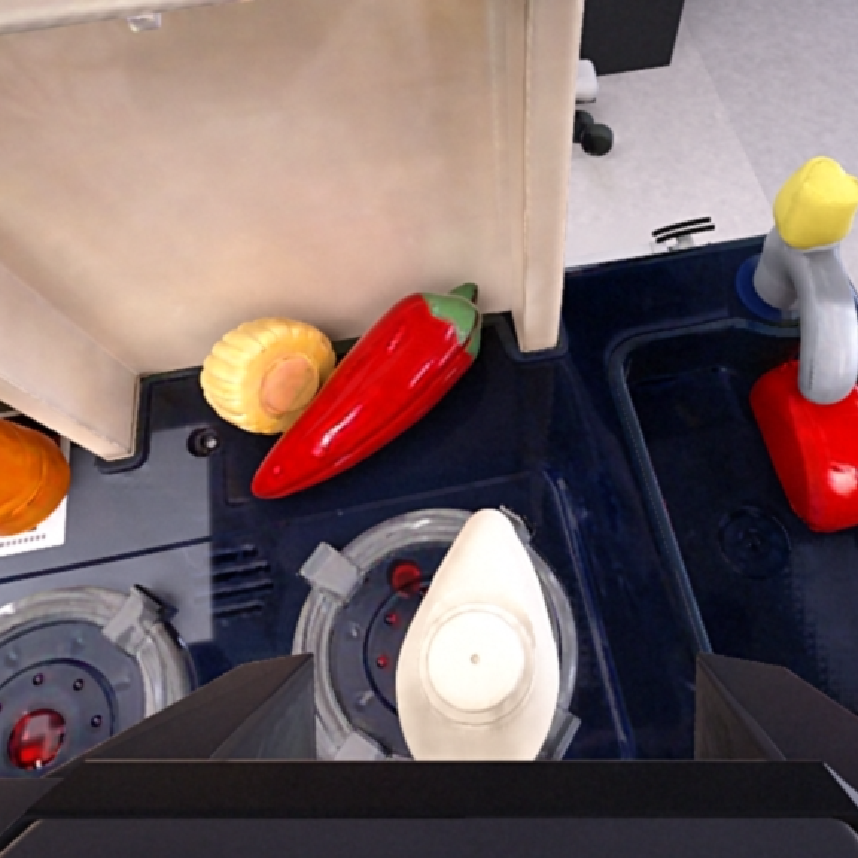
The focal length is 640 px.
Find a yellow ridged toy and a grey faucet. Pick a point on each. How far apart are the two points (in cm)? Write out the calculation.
Yellow ridged toy: at (246, 393), depth ≈ 18.8 cm
Grey faucet: at (815, 264), depth ≈ 19.2 cm
Difference across the image ≈ 17.3 cm
Depth difference = 19.2 - 18.8 = 0.4 cm
Total distance = √(difference across the image² + depth difference²) = √(17.3² + 0.4²) = 17.3 cm
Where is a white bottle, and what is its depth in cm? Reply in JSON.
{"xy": [475, 657], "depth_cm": 8.8}
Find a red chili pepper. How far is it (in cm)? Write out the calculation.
Position in the image: (396, 388)
Opposite edges: (271, 497), (477, 290)
Size in pixels = √((477 - 271)² + (497 - 290)²) = 292 px
Physical size ≈ 9.2 cm
Distance = focal length × physical size / size in pixels = 640 × 9.2 / 292 = 20.2 cm
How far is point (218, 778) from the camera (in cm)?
2.1
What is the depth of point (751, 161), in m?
0.962
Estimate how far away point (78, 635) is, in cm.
18.6
